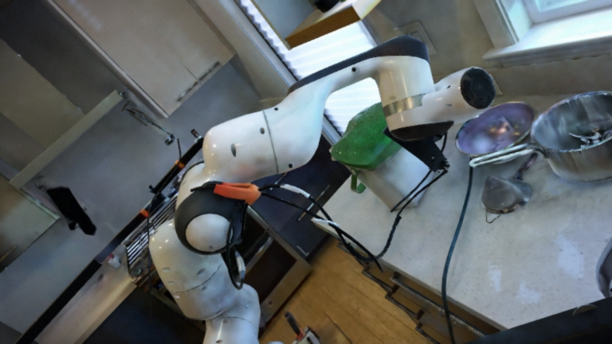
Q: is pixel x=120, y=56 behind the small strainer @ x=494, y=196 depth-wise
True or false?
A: true
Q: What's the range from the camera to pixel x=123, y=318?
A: 2.12 meters
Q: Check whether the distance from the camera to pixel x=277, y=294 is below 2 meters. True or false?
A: false
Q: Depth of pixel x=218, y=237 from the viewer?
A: 0.56 meters
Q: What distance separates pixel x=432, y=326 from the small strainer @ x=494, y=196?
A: 0.74 meters
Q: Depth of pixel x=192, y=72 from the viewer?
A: 2.44 meters
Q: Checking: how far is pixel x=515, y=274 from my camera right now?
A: 0.71 meters
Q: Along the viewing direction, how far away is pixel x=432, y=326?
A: 1.36 meters
